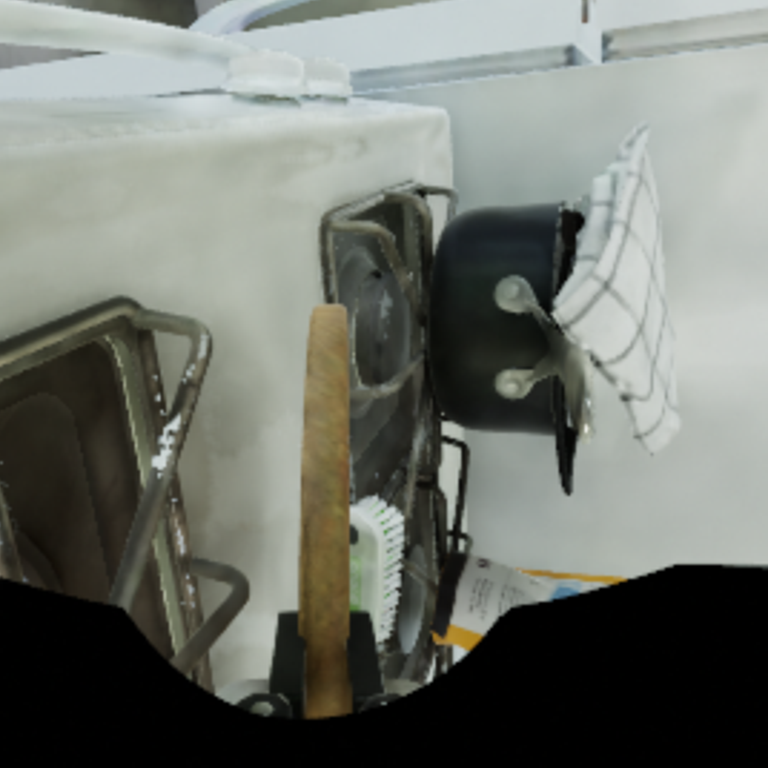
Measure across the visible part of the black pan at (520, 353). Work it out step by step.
True size ≈ 15.5 cm
Edges: (511, 204), (511, 432)
Size in the image = 432 − 204 = 228 px
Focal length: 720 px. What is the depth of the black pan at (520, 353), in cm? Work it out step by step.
Depth = focal length × true size ÷ size in the image = 720 × 15.5 ÷ 228 = 48.9 cm
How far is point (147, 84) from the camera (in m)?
0.781
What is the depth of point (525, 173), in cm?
66.2
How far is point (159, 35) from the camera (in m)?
0.473
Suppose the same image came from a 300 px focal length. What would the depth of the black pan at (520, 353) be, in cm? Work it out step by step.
Depth = focal length × true size ÷ size in the image = 300 × 15.5 ÷ 228 = 20.4 cm
